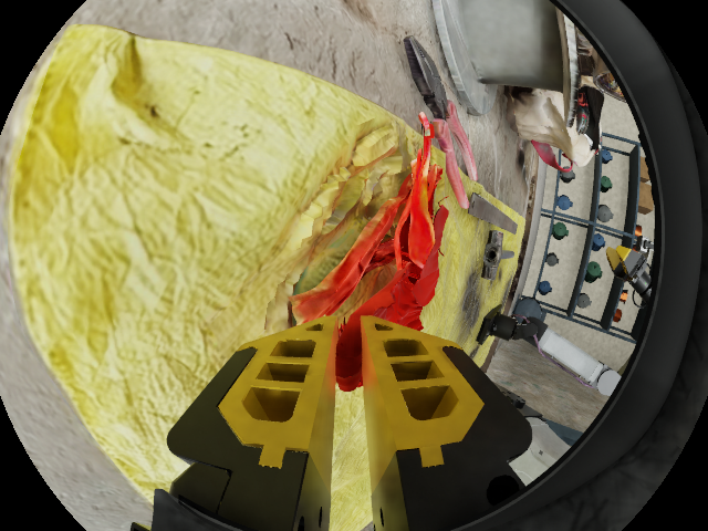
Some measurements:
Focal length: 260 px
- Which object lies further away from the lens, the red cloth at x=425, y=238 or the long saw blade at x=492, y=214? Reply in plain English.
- It would be the long saw blade.
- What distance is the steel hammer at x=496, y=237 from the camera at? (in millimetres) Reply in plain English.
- About 402 millimetres.
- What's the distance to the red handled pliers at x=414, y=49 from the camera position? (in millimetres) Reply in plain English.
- The depth is 147 millimetres.
